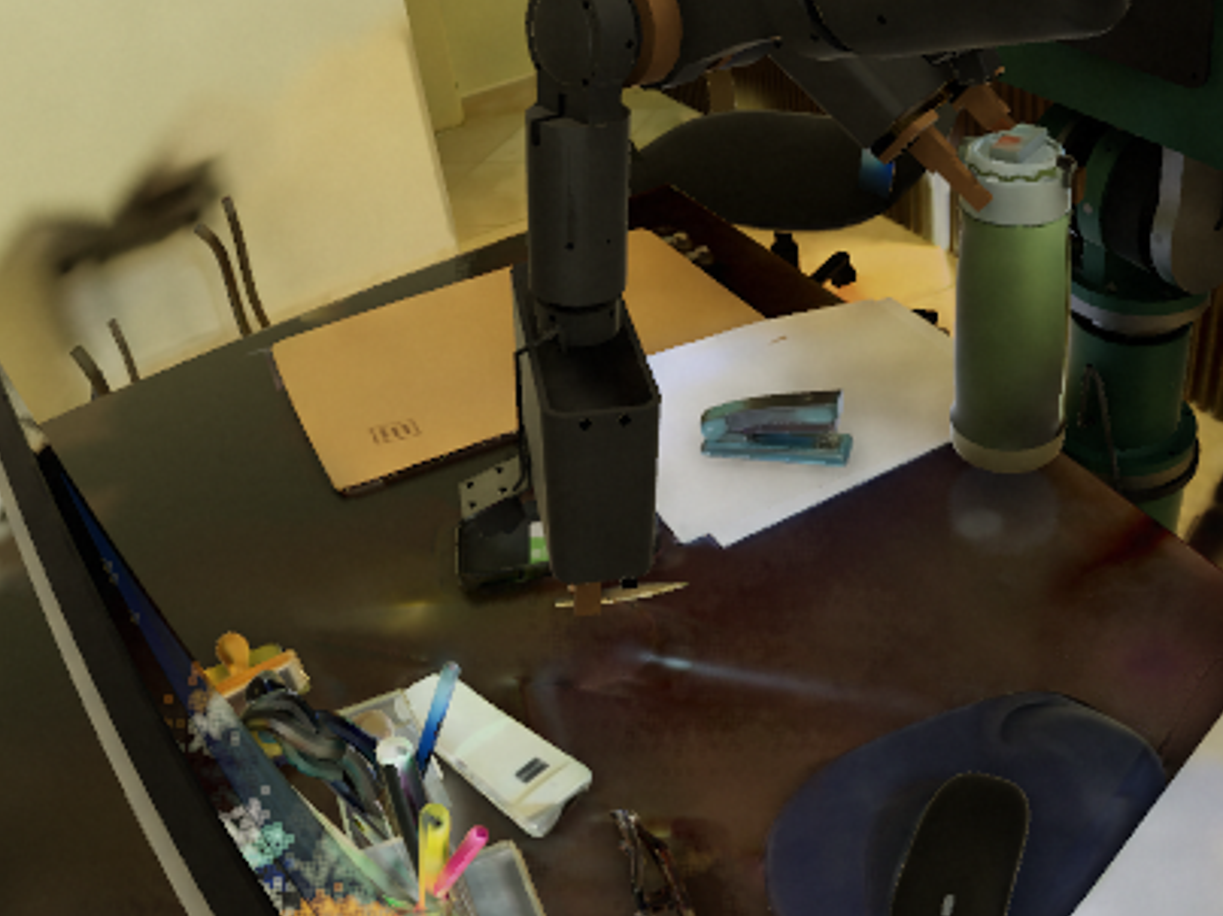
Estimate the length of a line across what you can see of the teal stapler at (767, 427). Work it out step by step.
Actual span ≈ 10.4 cm
Endpoints: (701, 427), (836, 427)
Span in pixels = 836 - 701 = 135 px
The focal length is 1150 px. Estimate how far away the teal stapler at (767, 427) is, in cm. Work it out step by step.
Depth = focal length × actual span / span in pixels = 1150 × 10.4 / 135 = 88.6 cm
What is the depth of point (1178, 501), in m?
0.95
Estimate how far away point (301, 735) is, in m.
0.52
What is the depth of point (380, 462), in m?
0.91
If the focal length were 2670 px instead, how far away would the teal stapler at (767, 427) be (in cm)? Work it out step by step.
Depth = focal length × actual span / span in pixels = 2670 × 10.4 / 135 = 205.7 cm
